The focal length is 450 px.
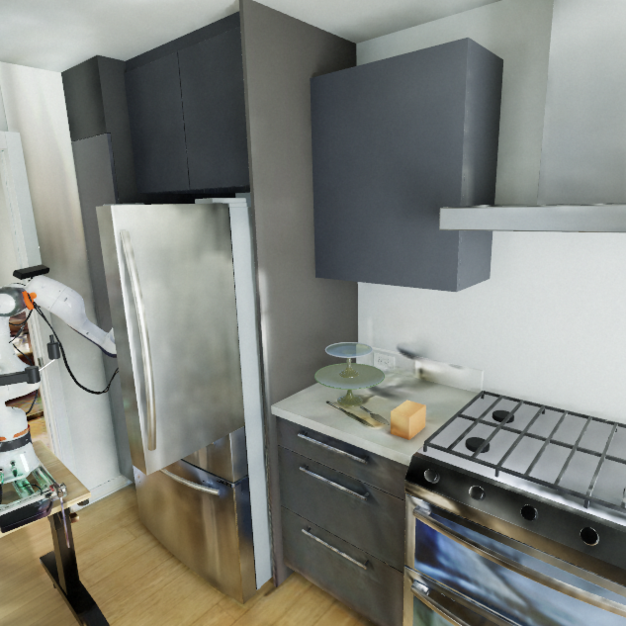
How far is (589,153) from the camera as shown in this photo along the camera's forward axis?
1.321 m

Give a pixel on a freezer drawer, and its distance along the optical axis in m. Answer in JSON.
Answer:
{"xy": [193, 521], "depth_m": 2.109}

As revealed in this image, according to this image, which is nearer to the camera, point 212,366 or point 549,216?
point 549,216

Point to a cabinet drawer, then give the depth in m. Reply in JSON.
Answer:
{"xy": [353, 523], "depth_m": 1.782}

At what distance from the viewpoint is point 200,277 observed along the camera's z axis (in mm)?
1578

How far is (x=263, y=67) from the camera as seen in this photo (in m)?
1.659

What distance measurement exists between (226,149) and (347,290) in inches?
33.95

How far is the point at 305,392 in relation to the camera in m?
2.052

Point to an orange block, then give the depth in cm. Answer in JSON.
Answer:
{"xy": [414, 416], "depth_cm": 161.8}

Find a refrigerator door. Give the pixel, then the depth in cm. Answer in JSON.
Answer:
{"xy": [172, 312], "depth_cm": 150.6}

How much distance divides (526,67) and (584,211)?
2.549 feet

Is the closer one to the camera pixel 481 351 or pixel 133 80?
pixel 481 351

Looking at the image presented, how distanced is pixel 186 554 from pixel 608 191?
7.574ft

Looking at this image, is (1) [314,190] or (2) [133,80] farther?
(2) [133,80]

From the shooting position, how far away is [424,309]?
2.094 m

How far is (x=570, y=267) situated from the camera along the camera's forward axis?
1676 millimetres

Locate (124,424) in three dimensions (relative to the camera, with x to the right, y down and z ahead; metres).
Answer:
(-1.127, 0.667, 2.703)

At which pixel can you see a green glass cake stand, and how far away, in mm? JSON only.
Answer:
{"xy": [368, 373], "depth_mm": 1940}

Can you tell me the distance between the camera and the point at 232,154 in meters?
1.811

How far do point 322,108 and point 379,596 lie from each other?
1.951 m

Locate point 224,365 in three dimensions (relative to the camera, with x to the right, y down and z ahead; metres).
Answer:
(-0.333, 0.198, 1.714)

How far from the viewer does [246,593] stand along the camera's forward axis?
2.015m
